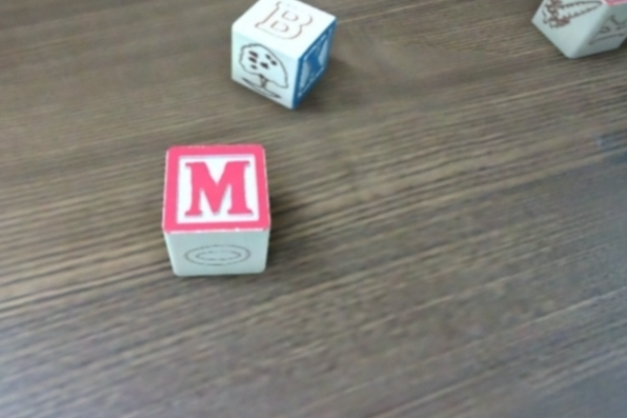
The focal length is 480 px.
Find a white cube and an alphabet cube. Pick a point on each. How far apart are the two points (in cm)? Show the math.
White cube: at (271, 27), depth ≈ 18.3 cm
Alphabet cube: at (228, 229), depth ≈ 13.3 cm
Offset in the image plane ≈ 7.1 cm
Depth offset = 18.3 − 13.3 = 5.0 cm
Straight-line distance = √(offset in the image plane² + depth offset²) = √(7.1² + 5.0²) = 8.7 cm
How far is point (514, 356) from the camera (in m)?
0.145
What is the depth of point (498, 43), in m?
0.229
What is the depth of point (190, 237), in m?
0.134
